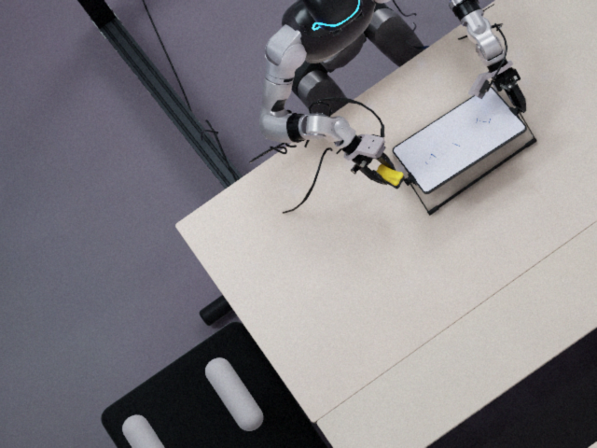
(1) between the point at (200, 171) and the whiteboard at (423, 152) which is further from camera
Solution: The point at (200, 171)
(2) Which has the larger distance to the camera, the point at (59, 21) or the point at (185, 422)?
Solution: The point at (59, 21)
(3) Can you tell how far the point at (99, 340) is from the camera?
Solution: Approximately 541 cm
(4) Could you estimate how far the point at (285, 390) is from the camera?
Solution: Approximately 487 cm
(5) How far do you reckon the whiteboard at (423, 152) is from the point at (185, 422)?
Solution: Approximately 95 cm
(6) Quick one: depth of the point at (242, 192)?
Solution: Approximately 464 cm
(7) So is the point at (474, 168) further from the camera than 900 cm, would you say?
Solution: Nope
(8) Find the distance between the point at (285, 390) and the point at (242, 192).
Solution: Approximately 56 cm
